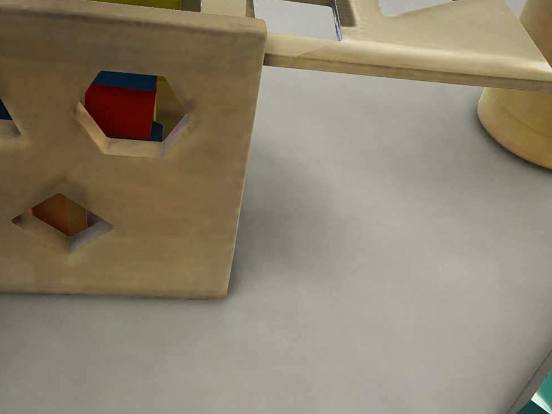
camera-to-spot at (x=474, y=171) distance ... 41 centimetres.
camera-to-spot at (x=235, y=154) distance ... 24 centimetres.
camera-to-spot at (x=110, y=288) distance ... 29 centimetres.
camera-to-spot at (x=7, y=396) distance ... 26 centimetres.
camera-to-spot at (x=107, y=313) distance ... 29 centimetres.
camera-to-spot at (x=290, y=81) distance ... 45 centimetres.
